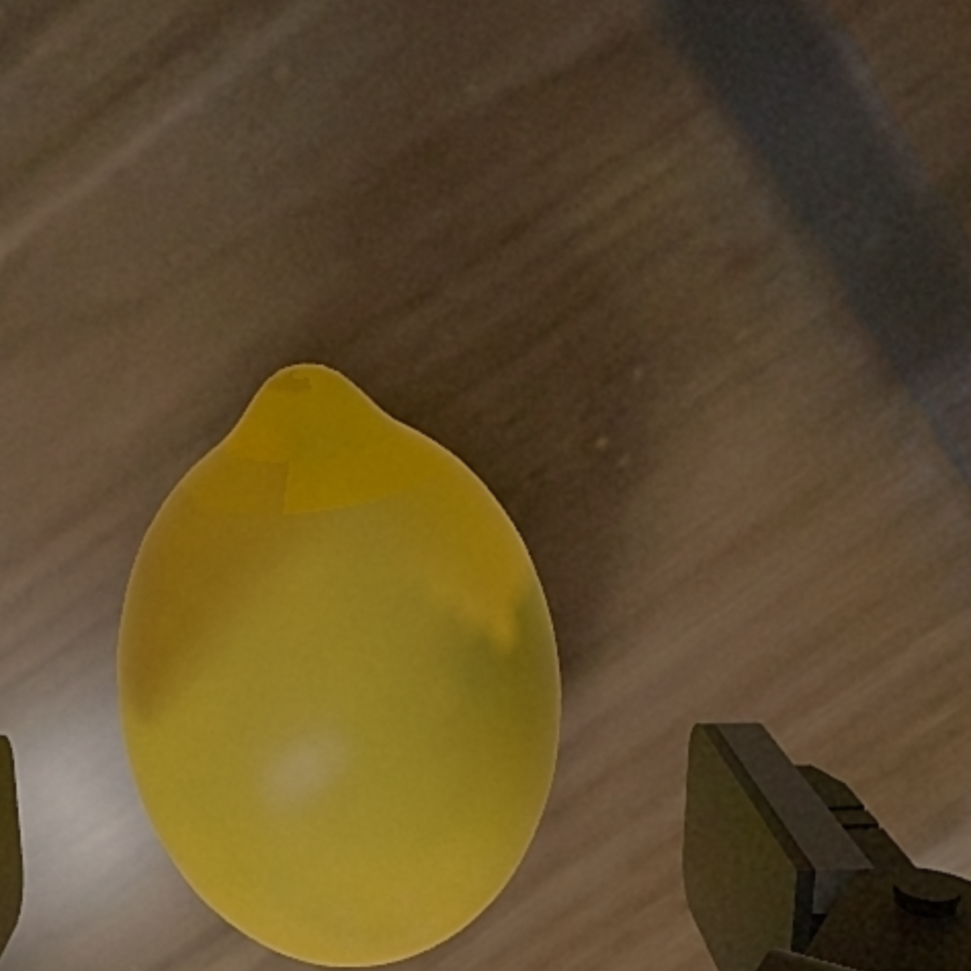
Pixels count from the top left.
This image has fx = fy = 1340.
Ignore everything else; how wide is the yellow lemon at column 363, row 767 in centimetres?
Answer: 6 cm
